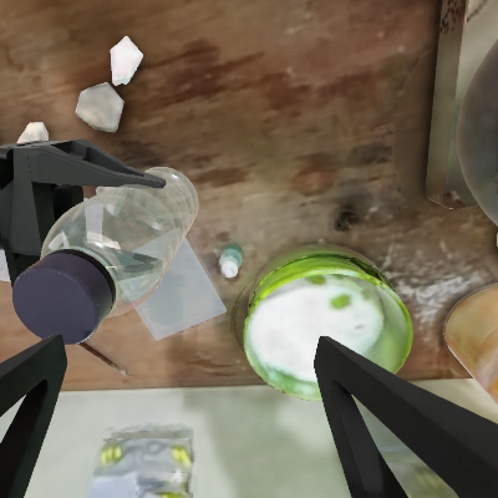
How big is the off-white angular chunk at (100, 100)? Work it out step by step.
Actual span ≈ 4.3 cm
Opposite edges: (94, 128), (105, 82)
Apparent span = √((105 − 94)² + (128 − 82)²) = 47 px
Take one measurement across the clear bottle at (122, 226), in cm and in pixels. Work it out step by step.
Actual span ≈ 5.7 cm
Opposite edges: (89, 197), (168, 266)
Apparent span = √((168 − 89)² + (266 − 197)²) = 105 px
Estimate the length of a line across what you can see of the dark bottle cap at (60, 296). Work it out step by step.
Actual span ≈ 3.7 cm
Opposite edges: (30, 266), (95, 331)
Apparent span = √((95 − 30)² + (331 − 266)²) = 92 px
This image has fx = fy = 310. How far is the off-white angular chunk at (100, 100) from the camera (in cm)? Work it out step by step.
Distance from the camera = focal length × actual span ÷ apparent span = 310 × 4.3 ÷ 47 = 28.4 cm
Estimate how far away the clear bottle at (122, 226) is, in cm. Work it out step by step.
Distance from the camera = focal length × actual span ÷ apparent span = 310 × 5.7 ÷ 105 = 16.8 cm
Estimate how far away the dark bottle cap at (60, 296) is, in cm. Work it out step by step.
Distance from the camera = focal length × actual span ÷ apparent span = 310 × 3.7 ÷ 92 = 12.5 cm
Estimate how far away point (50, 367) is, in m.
0.099
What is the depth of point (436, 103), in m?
0.266
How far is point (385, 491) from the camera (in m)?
0.083
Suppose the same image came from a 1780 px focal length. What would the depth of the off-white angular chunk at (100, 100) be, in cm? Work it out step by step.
Distance from the camera = focal length × actual span ÷ apparent span = 1780 × 4.3 ÷ 47 = 162.9 cm
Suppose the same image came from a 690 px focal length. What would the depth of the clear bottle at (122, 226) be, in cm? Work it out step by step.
Distance from the camera = focal length × actual span ÷ apparent span = 690 × 5.7 ÷ 105 = 37.5 cm
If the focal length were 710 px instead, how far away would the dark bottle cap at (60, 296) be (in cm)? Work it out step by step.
Distance from the camera = focal length × actual span ÷ apparent span = 710 × 3.7 ÷ 92 = 28.6 cm
